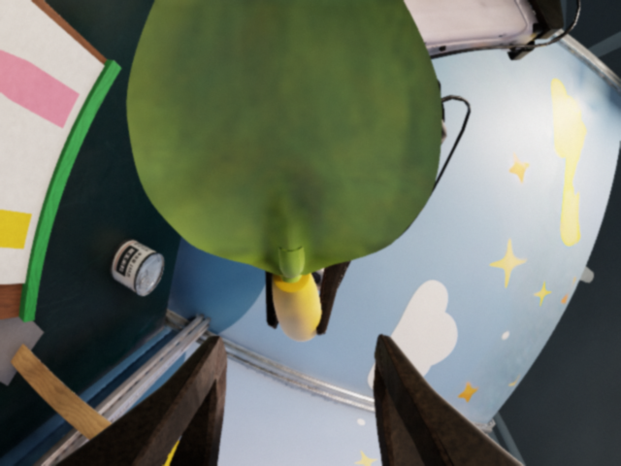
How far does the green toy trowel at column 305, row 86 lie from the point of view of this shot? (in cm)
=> 4.7 centimeters.
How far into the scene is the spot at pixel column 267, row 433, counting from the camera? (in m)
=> 0.484 meters.
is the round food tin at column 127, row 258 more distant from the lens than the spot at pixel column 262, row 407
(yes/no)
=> No.
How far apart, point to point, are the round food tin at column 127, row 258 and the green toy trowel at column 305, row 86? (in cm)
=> 43.0 centimeters.
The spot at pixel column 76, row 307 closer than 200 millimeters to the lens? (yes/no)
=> No.
